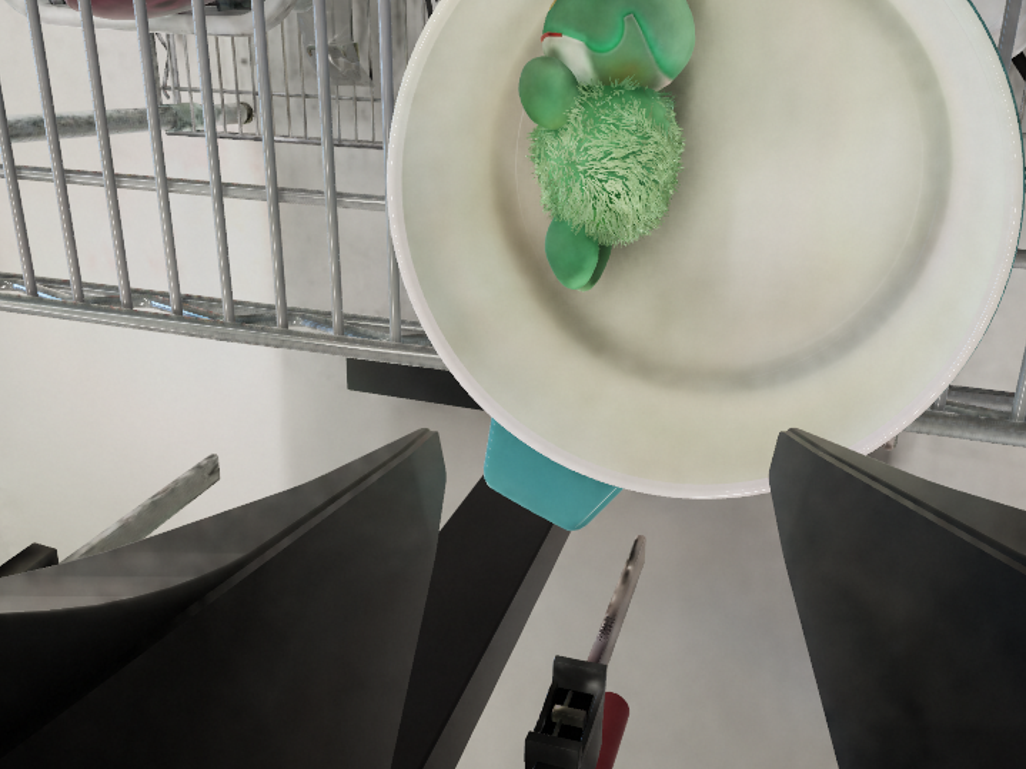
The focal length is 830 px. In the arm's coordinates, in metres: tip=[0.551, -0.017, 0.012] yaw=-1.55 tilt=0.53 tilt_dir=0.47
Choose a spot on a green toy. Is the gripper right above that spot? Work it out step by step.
Green toy: pixel (614, 27)
Where the gripper would land: (697, 282)
Error right in the picture ≈ -0.016 m
Error up in the picture ≈ 0.063 m
Picture right, in the arm's axes = (cos(yaw), sin(yaw)) = (cos(-1.55), sin(-1.55)) = (0.021, -1.000)
Picture up, in the arm's axes = (-sin(yaw), cos(yaw)) = (1.000, 0.021)
Move = error right * picture right + error up * picture up = -0.016 * (0.021, -1.000) + 0.063 * (1.000, 0.021) = (0.063, 0.017) m
Goal = tip + move = (0.551, -0.017) + (0.063, 0.017) = (0.614, 0.000) m
Distance to move = sqrt(0.063^2 + 0.017^2) = 0.065 m
Lined up (within 0.02 m)? 0.065 >= 0.02, so no
